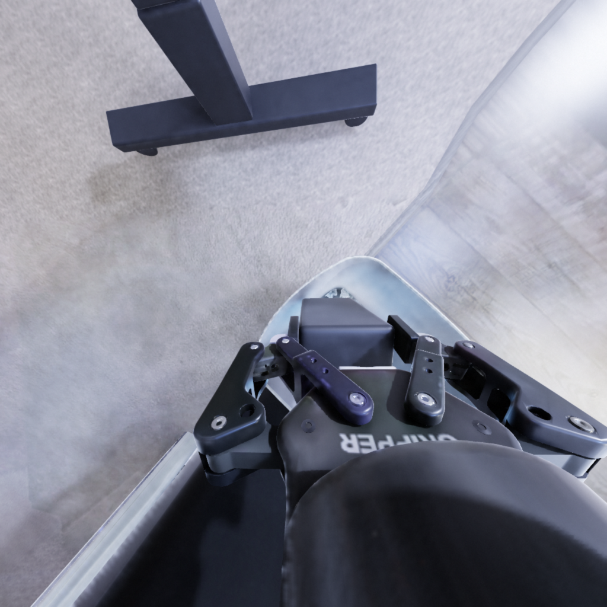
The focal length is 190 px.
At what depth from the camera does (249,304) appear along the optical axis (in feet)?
1.756

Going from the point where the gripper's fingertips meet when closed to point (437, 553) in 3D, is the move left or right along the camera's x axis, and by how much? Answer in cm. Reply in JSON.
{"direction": "left", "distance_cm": 1.6}

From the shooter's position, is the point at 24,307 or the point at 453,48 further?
the point at 24,307

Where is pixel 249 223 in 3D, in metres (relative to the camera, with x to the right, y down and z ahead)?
(-0.144, -0.214, 0.499)

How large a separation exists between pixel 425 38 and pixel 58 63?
90.0 centimetres

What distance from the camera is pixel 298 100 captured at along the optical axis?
1.225 feet

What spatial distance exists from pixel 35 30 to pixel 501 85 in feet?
3.721

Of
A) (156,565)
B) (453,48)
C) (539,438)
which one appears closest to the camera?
(539,438)

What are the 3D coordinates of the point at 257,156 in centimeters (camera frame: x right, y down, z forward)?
(-11.5, -36.9, 47.1)

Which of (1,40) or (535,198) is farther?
(1,40)

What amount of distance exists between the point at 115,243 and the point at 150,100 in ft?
1.261

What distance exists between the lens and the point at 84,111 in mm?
497

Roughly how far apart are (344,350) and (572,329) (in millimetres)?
711

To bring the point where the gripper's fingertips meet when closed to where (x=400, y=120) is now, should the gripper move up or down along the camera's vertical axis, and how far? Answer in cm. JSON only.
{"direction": "up", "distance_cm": 43.4}

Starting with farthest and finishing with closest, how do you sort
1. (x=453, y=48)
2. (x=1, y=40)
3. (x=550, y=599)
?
(x=1, y=40) > (x=453, y=48) > (x=550, y=599)

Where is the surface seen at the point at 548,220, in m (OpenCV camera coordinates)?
(0.566, -0.191, 0.434)

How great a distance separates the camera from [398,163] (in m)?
0.442

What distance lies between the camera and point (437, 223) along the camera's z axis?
458 millimetres

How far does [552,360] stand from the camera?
480 millimetres

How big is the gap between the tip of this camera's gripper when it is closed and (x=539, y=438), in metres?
0.119

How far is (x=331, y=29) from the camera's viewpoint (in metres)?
0.415

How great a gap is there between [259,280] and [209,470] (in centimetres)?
47.7

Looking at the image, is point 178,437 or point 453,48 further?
point 178,437

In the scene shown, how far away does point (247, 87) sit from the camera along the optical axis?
1.193 feet

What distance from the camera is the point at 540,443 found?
6.6 centimetres

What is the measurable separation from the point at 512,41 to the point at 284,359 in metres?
0.775

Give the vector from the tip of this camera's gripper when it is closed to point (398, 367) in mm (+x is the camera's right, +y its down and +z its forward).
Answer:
(166, 119, 227)
